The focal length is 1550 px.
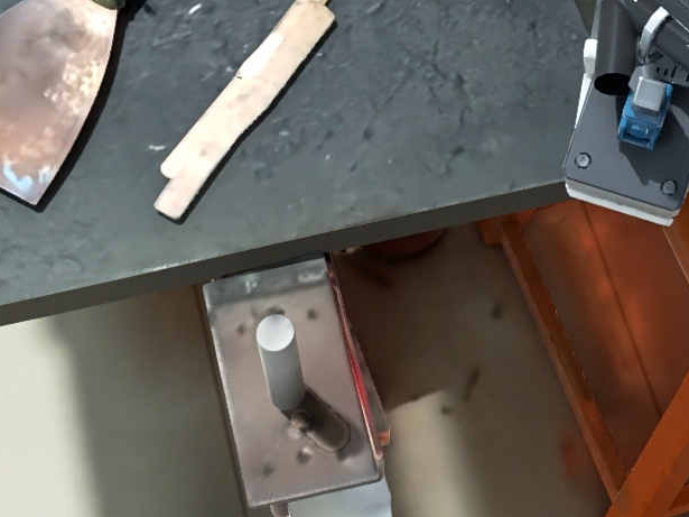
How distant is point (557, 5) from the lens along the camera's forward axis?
657mm

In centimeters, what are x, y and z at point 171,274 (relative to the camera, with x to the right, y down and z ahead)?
(-6.8, 0.6, 60.7)

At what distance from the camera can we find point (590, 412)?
1417 millimetres

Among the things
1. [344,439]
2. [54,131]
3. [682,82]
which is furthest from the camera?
[54,131]

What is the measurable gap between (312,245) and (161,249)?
2.34 inches

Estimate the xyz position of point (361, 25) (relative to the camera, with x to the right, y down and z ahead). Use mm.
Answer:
(7, -98, 653)

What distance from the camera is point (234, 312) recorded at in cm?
60.7

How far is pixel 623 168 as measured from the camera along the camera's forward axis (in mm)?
371

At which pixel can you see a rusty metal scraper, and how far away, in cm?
(1, 95), 63.0 cm

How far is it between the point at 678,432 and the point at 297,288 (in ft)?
2.337

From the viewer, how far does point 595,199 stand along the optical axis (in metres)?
0.400

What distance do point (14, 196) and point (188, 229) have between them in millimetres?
72

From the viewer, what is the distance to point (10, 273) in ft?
1.973

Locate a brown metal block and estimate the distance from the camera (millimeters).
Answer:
(290, 358), 548 millimeters

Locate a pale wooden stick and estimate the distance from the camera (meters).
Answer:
(210,145), 0.622 meters

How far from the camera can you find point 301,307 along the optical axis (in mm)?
608

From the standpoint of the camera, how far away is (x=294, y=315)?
60.7cm

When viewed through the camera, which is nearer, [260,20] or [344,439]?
[344,439]

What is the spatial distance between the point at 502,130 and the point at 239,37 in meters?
0.118

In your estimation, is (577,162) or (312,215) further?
(312,215)
